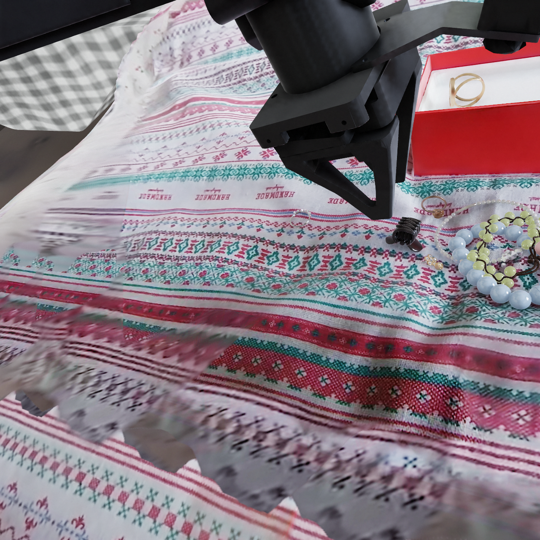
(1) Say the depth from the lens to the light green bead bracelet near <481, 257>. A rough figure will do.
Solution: 28 centimeters
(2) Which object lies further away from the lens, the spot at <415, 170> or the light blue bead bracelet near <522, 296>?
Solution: The spot at <415, 170>
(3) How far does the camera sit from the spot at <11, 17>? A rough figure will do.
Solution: 20 centimeters
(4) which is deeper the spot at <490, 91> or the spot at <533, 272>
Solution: The spot at <490, 91>
